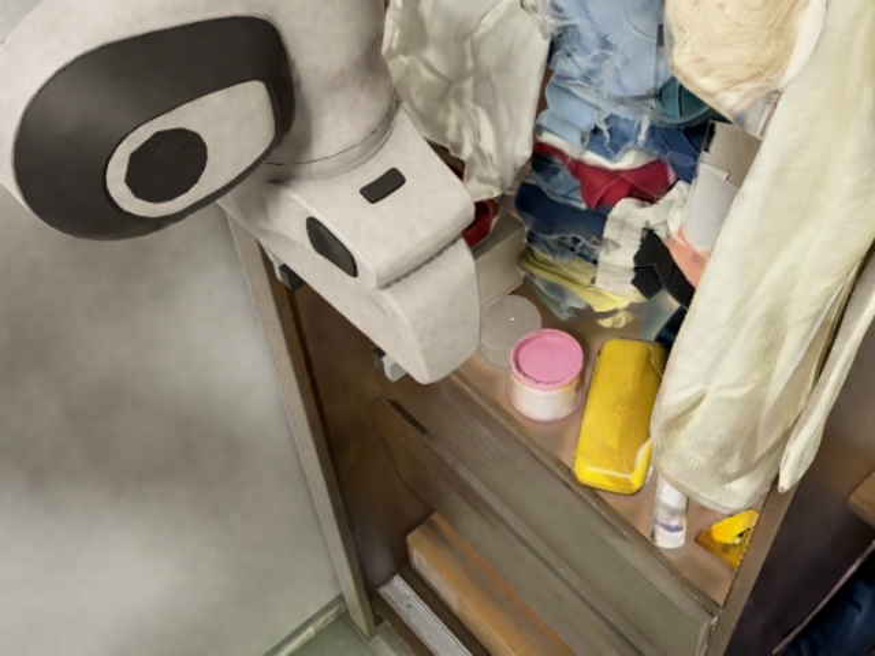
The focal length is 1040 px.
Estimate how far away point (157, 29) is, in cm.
36.0
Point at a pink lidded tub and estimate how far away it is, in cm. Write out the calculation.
Location: (527, 401)
Endpoints: (509, 396), (579, 399)
Apparent span = √((579 - 509)² + (399 - 396)²) = 70 px
Real span ≈ 6.6 cm
Depth = focal length × real span / apparent span = 1040 × 6.6 / 70 = 98.1 cm
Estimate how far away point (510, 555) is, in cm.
119.7
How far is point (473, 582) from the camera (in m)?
1.521
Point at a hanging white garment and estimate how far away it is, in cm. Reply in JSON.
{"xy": [770, 276], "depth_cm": 51.9}
